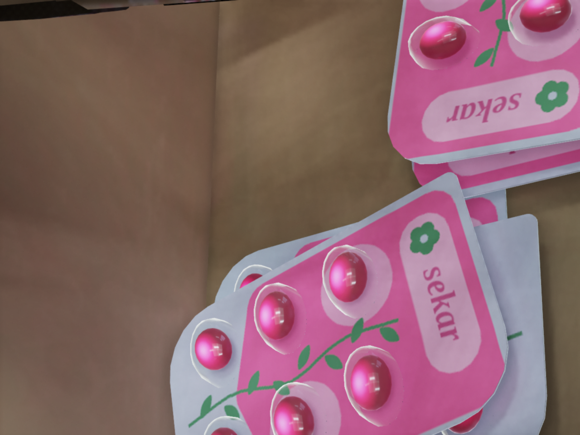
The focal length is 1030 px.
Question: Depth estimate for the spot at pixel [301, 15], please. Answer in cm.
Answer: 41.2 cm.

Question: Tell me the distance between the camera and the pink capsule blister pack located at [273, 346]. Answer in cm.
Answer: 31.5 cm.

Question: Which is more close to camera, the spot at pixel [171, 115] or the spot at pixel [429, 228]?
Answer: The spot at pixel [429, 228].

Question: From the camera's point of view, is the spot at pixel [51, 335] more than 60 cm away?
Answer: No.

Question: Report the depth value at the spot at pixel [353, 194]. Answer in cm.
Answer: 35.7 cm.

